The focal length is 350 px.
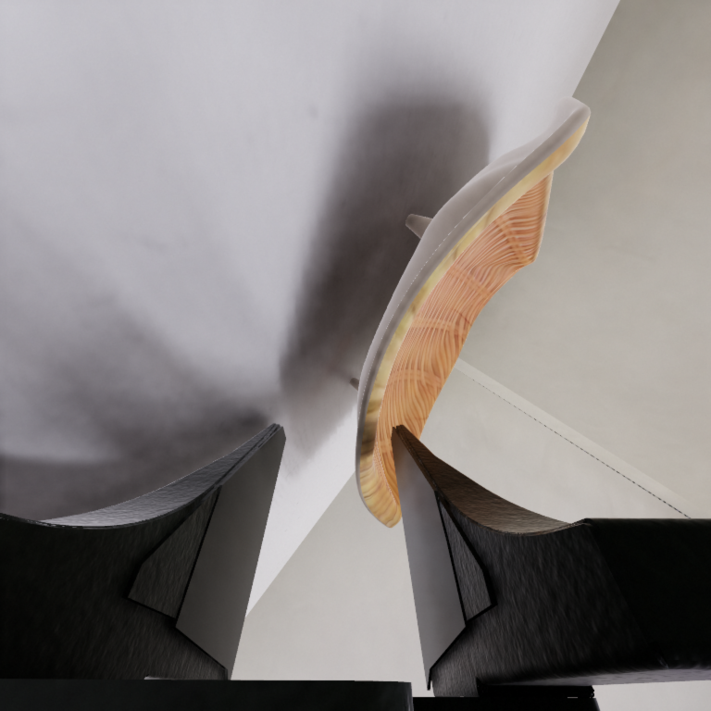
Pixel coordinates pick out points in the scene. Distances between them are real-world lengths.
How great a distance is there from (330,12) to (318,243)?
0.05 meters

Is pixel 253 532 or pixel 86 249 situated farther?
pixel 253 532

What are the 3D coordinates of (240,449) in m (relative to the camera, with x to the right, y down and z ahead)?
(-0.036, 0.030, 0.110)

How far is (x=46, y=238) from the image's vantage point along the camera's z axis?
0.156 ft

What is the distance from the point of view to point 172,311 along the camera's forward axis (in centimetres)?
7.2

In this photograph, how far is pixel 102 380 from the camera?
6.8cm

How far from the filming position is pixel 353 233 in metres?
0.12

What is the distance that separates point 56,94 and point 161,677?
0.09 metres

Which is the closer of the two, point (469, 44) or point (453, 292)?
point (469, 44)

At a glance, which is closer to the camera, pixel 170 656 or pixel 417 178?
pixel 170 656

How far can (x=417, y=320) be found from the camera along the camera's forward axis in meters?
0.22

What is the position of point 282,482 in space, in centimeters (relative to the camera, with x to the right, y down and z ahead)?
(-4.7, 8.2, 22.4)

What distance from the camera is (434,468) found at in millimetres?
95

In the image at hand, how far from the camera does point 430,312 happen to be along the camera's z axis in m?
0.23

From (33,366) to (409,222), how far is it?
12.9 centimetres

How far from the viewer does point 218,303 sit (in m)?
0.08
